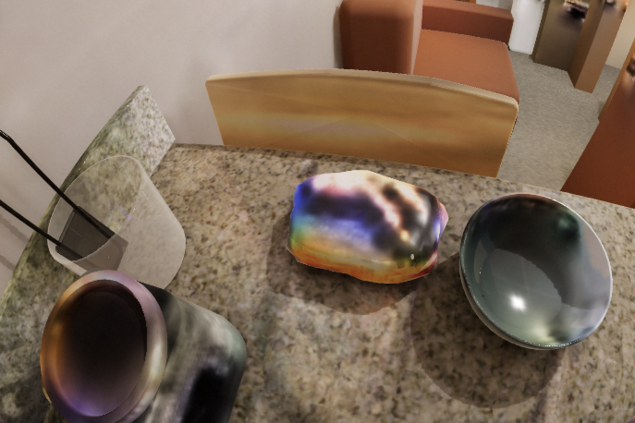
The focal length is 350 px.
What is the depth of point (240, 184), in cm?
40.7
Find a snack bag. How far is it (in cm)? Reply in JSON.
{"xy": [384, 214], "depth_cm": 31.5}
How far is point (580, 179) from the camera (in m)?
1.184
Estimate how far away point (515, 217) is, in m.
0.331
